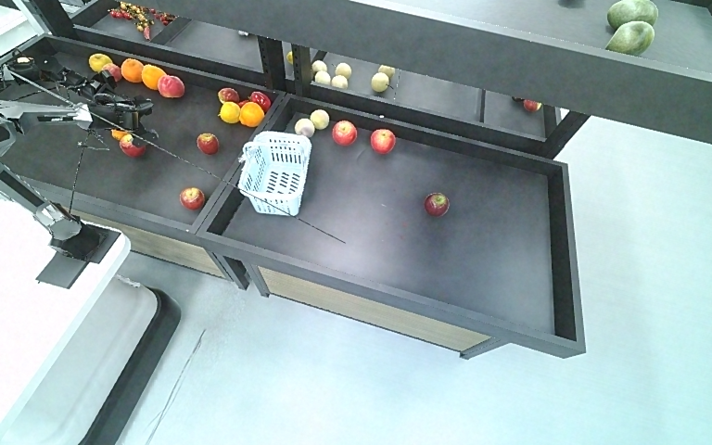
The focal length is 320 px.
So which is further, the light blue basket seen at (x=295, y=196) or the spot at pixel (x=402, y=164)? the spot at pixel (x=402, y=164)
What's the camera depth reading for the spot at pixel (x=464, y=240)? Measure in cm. 114.5cm
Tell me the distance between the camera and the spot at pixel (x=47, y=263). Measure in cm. 88.4cm
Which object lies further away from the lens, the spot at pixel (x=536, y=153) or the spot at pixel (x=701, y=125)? the spot at pixel (x=536, y=153)
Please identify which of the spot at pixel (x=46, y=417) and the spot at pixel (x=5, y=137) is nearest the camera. the spot at pixel (x=5, y=137)
